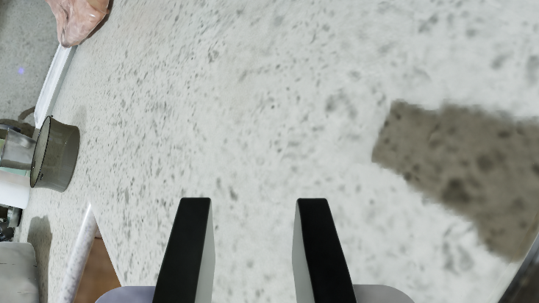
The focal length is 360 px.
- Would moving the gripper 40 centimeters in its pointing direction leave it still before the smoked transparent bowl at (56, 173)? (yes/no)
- no
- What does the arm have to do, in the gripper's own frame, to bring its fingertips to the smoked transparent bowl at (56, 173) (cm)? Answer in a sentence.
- Measured from the fingertips in the gripper's own frame, the smoked transparent bowl at (56, 173) lies 24.9 centimeters left, 16.3 centimeters down and 27.9 centimeters forward.
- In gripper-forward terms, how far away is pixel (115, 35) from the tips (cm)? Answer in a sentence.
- The approach depth from the fingertips to pixel (115, 35) is about 39.3 centimeters.
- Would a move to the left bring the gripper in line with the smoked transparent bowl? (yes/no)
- yes
